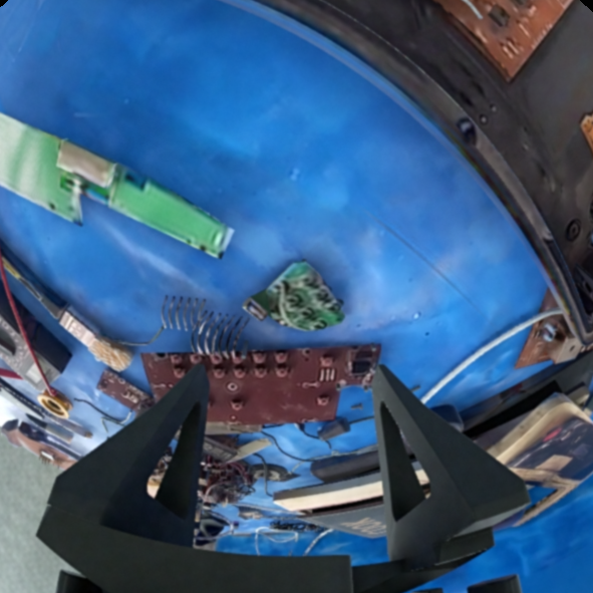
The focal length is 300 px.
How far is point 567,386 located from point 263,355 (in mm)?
332

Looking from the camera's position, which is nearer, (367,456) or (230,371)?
(230,371)

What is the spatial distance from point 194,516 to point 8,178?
18.9 centimetres

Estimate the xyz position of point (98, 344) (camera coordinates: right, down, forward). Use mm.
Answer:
(-141, 32, 176)

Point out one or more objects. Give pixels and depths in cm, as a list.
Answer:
- long orange-brown circuit board [510, 67]: 8.0 cm
- small green circuit board [287, 302]: 16.0 cm
- long green circuit board [11, 166]: 9.2 cm

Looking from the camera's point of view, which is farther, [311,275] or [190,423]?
[311,275]

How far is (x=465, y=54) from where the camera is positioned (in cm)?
8.4

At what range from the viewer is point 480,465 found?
54 millimetres

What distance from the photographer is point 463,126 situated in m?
0.076

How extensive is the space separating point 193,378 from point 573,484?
45.5 centimetres

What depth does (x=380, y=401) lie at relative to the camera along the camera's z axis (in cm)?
10.7

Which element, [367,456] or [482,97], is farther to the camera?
[367,456]

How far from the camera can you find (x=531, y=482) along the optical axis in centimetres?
19.4

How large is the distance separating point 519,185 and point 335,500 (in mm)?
322

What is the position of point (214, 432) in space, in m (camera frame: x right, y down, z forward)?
(-0.065, 0.107, 0.209)

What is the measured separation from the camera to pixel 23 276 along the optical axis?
0.142m

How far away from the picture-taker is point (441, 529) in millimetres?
51

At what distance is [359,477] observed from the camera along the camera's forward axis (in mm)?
261
